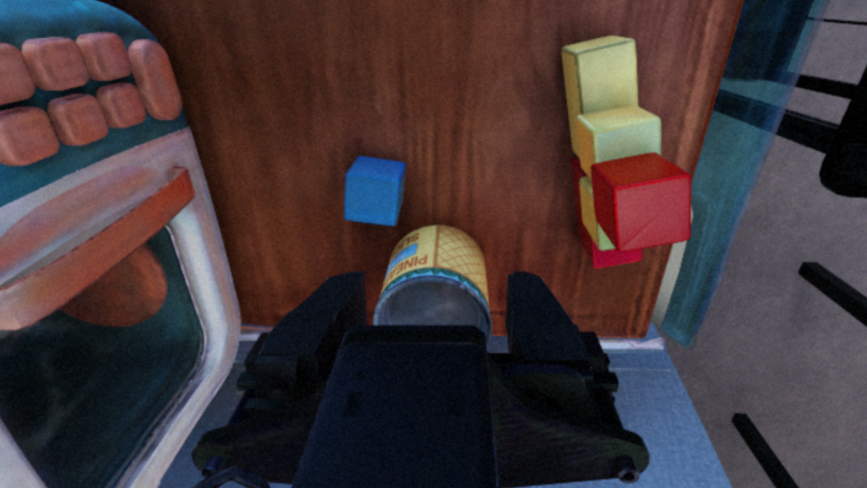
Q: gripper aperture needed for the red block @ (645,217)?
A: ~40 mm.
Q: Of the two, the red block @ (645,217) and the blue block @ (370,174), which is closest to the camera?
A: The red block.
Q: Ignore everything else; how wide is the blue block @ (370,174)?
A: ~31 mm.
